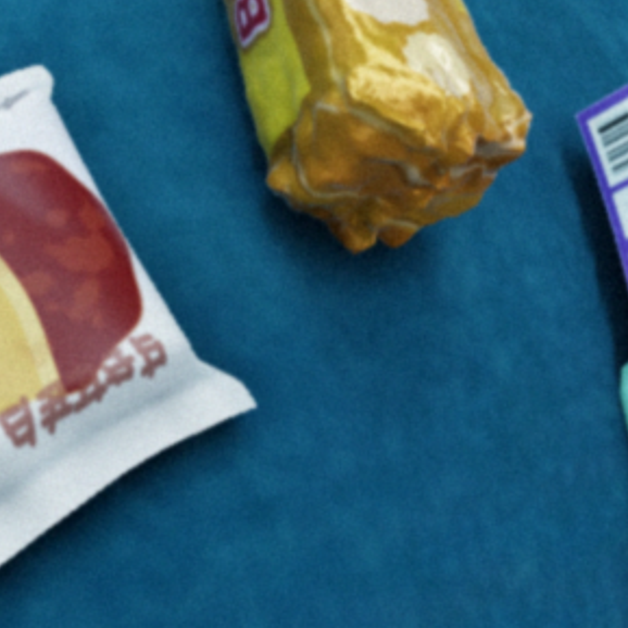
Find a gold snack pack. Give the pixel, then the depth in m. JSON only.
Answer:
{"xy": [372, 151], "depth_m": 0.148}

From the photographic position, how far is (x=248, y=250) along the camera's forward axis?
6.90 inches

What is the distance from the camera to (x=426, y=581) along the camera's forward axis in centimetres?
16.6

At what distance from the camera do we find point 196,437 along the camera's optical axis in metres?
0.150

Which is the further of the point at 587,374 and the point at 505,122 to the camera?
the point at 587,374

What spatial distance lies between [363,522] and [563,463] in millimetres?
78

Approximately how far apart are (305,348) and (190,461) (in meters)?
0.042

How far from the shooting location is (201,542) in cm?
14.1

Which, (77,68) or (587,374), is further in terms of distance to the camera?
(587,374)

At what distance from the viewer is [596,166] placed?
250 millimetres

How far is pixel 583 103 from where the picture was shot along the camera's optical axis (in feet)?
0.983

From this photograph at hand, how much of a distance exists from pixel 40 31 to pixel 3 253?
0.281ft

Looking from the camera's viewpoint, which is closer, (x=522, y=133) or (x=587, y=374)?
(x=522, y=133)

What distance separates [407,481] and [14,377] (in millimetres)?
102

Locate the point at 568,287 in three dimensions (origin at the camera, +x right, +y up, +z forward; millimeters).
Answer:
(89, 9, 237)

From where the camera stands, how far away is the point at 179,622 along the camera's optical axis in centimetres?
13.3

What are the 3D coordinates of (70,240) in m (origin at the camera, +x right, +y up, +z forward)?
(-0.045, 0.014, 0.127)

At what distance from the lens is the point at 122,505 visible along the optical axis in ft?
0.446
